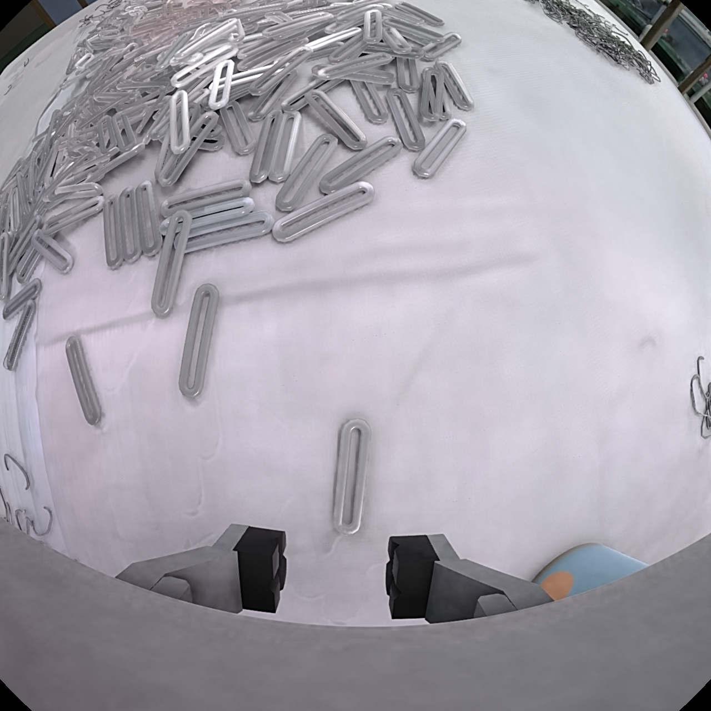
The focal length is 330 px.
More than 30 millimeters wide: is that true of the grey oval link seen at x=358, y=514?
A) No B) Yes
A) No

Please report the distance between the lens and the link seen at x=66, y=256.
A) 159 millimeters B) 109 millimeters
A) 159 millimeters

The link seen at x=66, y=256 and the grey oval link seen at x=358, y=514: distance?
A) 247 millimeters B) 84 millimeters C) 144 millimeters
A) 247 millimeters

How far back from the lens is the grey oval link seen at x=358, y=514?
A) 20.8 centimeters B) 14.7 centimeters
B) 14.7 centimeters

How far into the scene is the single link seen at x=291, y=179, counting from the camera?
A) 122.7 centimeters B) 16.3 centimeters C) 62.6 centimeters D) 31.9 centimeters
B) 16.3 centimeters

